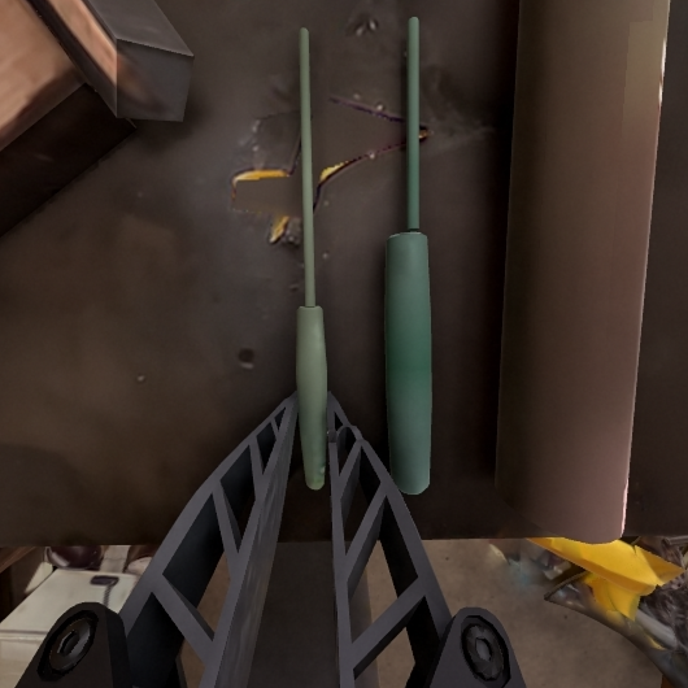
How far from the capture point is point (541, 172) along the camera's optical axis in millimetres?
73

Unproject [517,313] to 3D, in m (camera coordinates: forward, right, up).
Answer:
(0.084, 0.054, 0.011)

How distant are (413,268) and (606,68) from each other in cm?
6.6

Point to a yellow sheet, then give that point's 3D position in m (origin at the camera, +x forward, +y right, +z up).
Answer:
(645, 569), at (0.875, 0.865, -0.631)

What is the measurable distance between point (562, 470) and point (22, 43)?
19.7 centimetres

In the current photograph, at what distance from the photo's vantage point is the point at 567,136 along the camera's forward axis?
0.223 ft

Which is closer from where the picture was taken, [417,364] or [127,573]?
[417,364]

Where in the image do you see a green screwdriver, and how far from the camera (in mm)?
[401, 339], 89 mm

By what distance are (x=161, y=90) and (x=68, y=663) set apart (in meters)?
0.123

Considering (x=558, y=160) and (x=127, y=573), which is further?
(x=127, y=573)

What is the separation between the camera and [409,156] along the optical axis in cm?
8.5

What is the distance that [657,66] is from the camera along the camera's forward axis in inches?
2.46

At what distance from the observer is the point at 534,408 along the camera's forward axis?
83 mm

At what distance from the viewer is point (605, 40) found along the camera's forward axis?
0.062 m

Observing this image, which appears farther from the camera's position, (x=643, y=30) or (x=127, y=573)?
(x=127, y=573)

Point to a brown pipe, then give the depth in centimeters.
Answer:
(600, 194), 6.7 centimeters

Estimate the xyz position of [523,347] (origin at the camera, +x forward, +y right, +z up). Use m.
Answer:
(0.084, 0.054, 0.001)

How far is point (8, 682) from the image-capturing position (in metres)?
0.657

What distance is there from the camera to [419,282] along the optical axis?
8.5cm

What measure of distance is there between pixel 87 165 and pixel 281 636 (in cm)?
30.7
